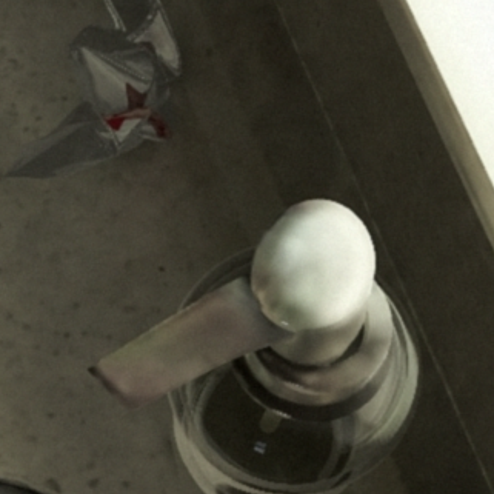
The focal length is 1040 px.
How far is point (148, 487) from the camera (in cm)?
38.1
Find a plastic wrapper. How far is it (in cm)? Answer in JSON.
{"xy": [142, 100], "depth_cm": 39.7}
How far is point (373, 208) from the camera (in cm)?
40.4
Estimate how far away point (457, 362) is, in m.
0.37
